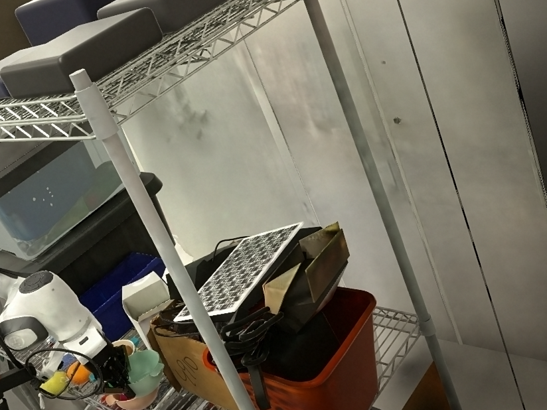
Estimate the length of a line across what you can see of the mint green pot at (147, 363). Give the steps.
Actual size ≈ 11.1 cm
Opposite edges: (145, 396), (146, 349)
Size in pixels = √((146 - 145)² + (396 - 349)²) = 47 px
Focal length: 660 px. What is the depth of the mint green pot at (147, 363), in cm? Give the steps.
Distance from the camera = focal length · actual size / size in pixels = 660 · 11.1 / 47 = 155.9 cm
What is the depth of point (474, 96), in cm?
182.3
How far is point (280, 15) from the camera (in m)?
2.10
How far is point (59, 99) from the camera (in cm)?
95.4
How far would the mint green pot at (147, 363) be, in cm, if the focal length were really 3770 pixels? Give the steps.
Distance from the camera = focal length · actual size / size in pixels = 3770 · 11.1 / 47 = 890.4 cm
